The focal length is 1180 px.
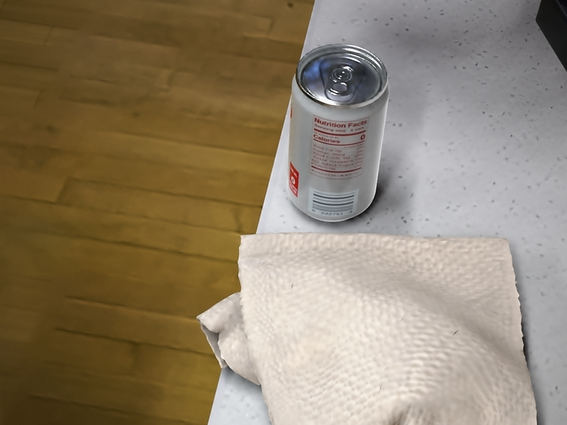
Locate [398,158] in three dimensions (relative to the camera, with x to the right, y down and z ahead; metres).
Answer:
(0.077, -0.036, 0.792)

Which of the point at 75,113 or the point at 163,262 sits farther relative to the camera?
the point at 75,113

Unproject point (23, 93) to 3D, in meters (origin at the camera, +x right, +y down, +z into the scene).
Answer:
(-0.454, -0.208, 2.065)

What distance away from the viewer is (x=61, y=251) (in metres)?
1.837

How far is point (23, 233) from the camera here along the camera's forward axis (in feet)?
6.098

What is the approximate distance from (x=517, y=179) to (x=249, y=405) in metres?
0.248

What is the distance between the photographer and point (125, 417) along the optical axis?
1.647m

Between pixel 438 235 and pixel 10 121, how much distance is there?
4.595ft

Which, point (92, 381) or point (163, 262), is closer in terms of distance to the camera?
point (92, 381)

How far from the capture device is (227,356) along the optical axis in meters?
0.658

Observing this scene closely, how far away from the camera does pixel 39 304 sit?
1.769 m

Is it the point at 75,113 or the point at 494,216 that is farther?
the point at 75,113

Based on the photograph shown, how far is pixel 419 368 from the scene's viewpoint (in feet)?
1.995

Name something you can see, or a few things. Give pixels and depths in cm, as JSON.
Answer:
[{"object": "soda can", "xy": [321, 161], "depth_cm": 70.5}]

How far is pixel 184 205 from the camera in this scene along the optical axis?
6.259ft

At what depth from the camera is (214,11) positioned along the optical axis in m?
2.228

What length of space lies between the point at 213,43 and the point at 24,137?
1.307 ft

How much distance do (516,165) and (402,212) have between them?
0.297 feet
